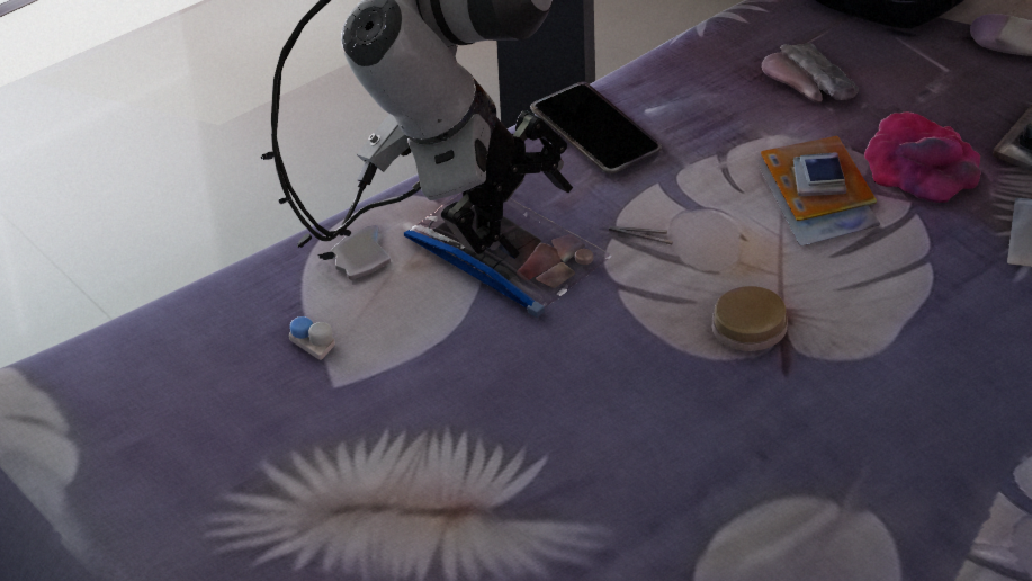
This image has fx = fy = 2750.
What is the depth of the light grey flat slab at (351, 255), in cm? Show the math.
True size ~ 5.4 cm
Edge pixels: (335, 262), (380, 245)
Size in the image = sqrt((380 - 335)**2 + (262 - 245)**2) = 48 px
Distance from the camera = focal length * true size / size in the image = 2750 * 5.4 / 48 = 309.4 cm
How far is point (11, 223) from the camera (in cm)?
374.9
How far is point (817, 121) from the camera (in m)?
3.098
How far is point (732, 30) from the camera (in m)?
3.230
